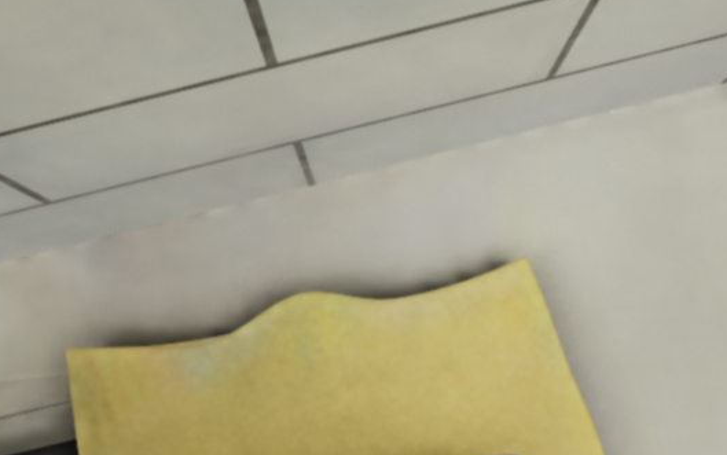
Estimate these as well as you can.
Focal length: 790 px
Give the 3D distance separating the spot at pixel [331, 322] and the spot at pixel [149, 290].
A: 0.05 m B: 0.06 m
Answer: A
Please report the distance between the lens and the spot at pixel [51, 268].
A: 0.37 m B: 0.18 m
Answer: B
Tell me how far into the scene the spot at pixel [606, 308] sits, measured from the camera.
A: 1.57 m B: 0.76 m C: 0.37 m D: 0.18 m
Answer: D
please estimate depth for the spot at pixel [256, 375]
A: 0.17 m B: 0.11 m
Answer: A
